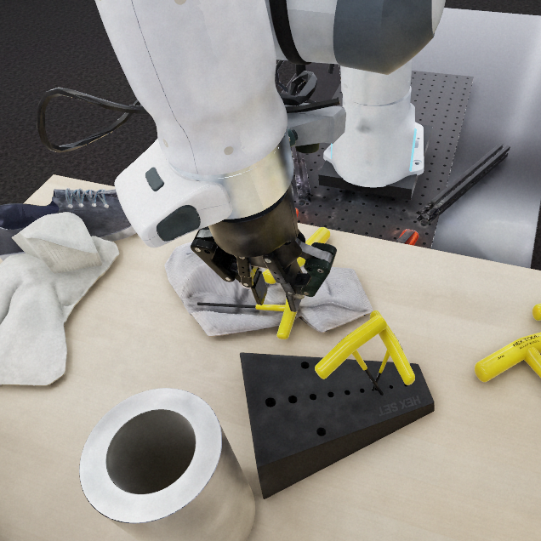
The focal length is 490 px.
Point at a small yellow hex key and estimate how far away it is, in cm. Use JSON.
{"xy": [335, 359], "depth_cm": 43.3}
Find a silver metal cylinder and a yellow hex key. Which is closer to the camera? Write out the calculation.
Silver metal cylinder: pixel (208, 507), depth ≈ 34.5 cm
Yellow hex key: pixel (291, 317), depth ≈ 58.0 cm
Comparison: 34.5 < 58.0
Closer: silver metal cylinder
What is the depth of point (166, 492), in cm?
32.4
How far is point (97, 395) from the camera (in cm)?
55.2
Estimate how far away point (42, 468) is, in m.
0.503
